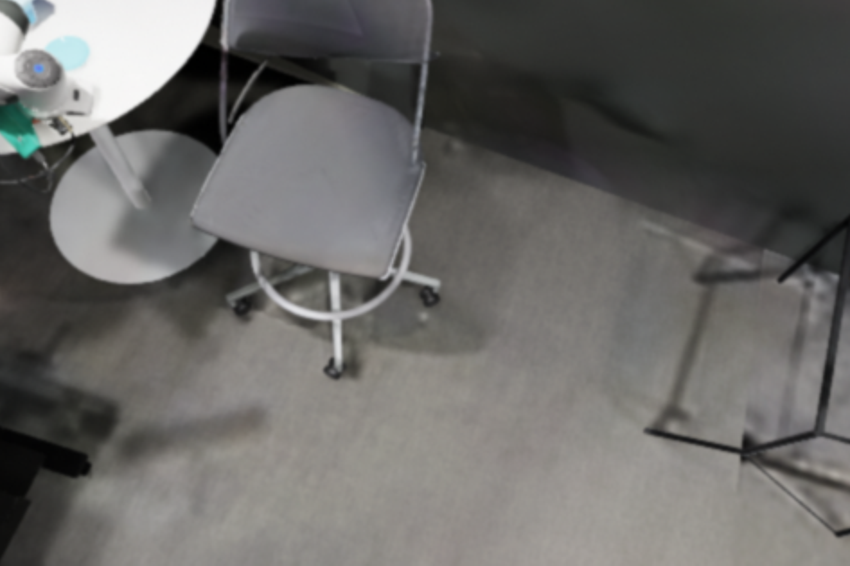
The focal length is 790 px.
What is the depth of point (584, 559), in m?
2.366
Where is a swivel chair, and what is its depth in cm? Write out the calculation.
Pixel: (336, 211)
Edge pixels: (215, 163), (425, 163)
Span in the image = 425 - 215 = 210 px
Actual span ≈ 52.5 cm
Distance = focal length * actual span / span in the image = 790 * 52.5 / 210 = 197.5 cm
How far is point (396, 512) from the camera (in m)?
2.371
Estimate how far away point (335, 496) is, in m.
2.375
